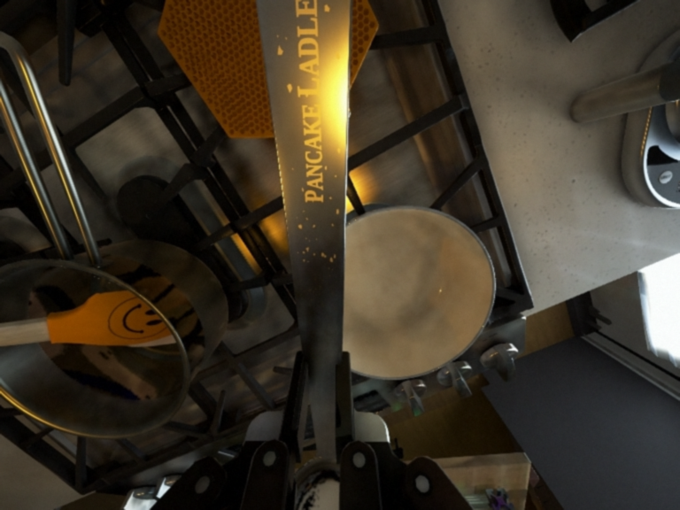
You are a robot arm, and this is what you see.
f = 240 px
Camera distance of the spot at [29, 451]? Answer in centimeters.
Approx. 37.3 cm
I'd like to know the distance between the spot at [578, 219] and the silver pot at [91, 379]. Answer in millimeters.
Approx. 605 mm
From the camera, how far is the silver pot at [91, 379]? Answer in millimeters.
Approx. 254 mm
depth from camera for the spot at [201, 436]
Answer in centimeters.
Approx. 36.5 cm
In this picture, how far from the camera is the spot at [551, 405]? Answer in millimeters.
Approx. 1187 mm
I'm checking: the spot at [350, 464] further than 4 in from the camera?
No
